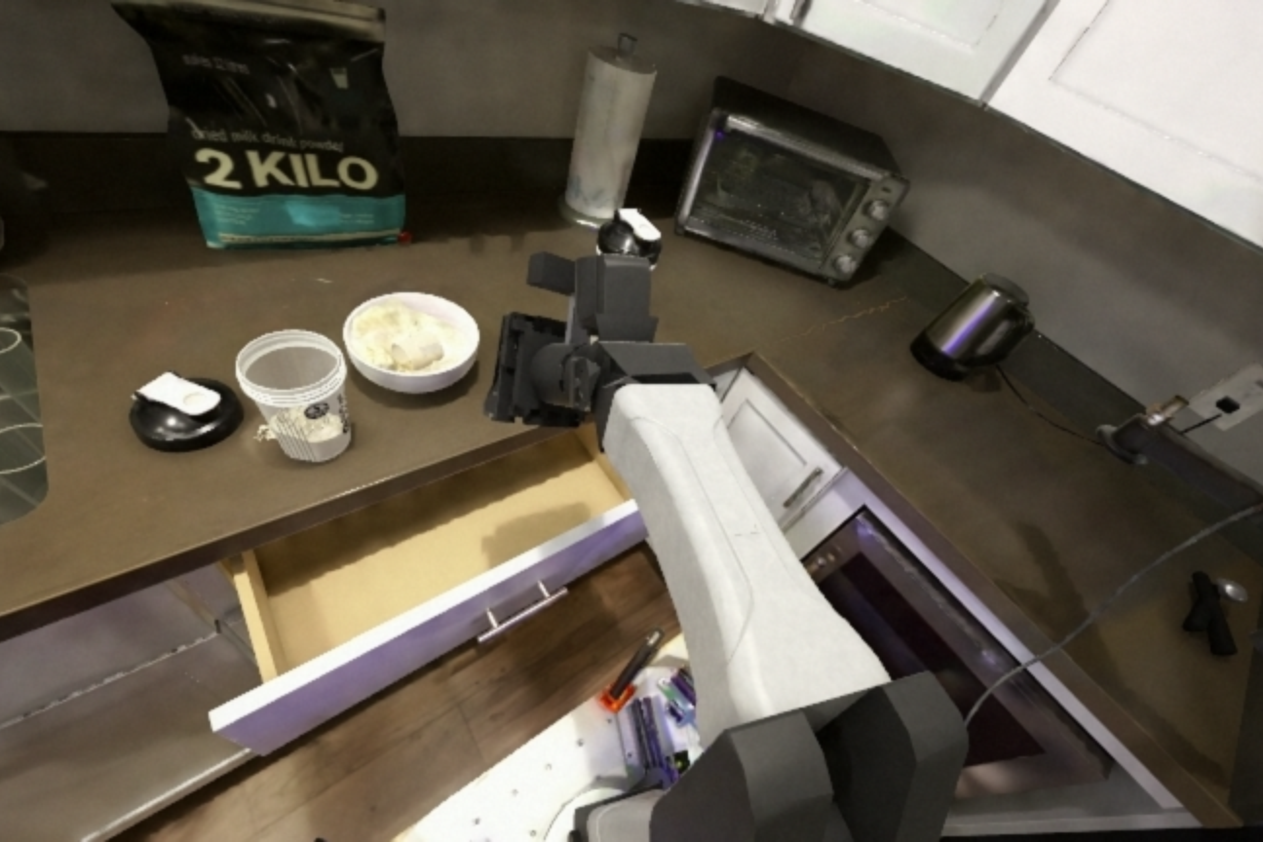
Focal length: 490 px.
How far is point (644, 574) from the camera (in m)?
1.612
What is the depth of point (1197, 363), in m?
0.951
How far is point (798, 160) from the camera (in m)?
1.019
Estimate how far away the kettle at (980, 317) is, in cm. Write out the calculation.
Physical span ~ 15.0 cm
Endpoints: (959, 296), (1013, 350)
Span in the image = sqrt((1013 - 959)**2 + (350 - 296)**2) = 76 px
Distance from the camera = focal length * physical span / span in the image = 490 * 15.0 / 76 = 96.7 cm
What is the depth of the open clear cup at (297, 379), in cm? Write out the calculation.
Physical span ~ 14.7 cm
Endpoints: (267, 334), (344, 448)
Span in the image = sqrt((344 - 267)**2 + (448 - 334)**2) = 138 px
Distance from the camera = focal length * physical span / span in the image = 490 * 14.7 / 138 = 52.2 cm
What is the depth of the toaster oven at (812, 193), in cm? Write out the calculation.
Physical span ~ 44.9 cm
Endpoints: (690, 151), (889, 220)
Span in the image = sqrt((889 - 690)**2 + (220 - 151)**2) = 211 px
Distance from the camera = focal length * physical span / span in the image = 490 * 44.9 / 211 = 104.3 cm
